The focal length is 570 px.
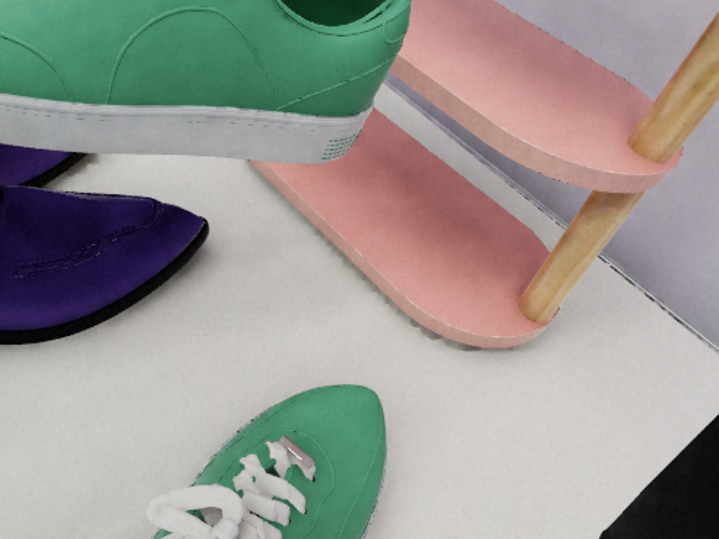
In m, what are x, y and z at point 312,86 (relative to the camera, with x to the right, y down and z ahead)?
(-0.025, -0.095, 0.291)

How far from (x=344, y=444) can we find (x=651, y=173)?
0.252m

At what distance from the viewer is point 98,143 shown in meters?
0.265

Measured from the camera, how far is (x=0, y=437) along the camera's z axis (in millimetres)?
337

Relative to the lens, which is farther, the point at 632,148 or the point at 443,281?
the point at 443,281

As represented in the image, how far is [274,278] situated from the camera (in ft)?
1.568

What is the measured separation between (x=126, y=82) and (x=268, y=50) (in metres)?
0.067

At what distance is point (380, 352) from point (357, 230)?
0.382 ft

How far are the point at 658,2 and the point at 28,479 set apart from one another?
24.61 inches

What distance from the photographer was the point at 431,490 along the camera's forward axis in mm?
388

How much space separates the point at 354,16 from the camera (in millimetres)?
329

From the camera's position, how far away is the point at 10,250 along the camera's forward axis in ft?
1.158

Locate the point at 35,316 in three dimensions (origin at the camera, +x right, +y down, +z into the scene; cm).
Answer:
(-21.2, 3.0, 37.0)

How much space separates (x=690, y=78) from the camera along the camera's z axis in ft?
1.103

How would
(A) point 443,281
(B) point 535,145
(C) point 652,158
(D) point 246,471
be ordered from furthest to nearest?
1. (A) point 443,281
2. (C) point 652,158
3. (B) point 535,145
4. (D) point 246,471

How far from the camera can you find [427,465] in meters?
0.400

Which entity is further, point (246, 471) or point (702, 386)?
point (702, 386)
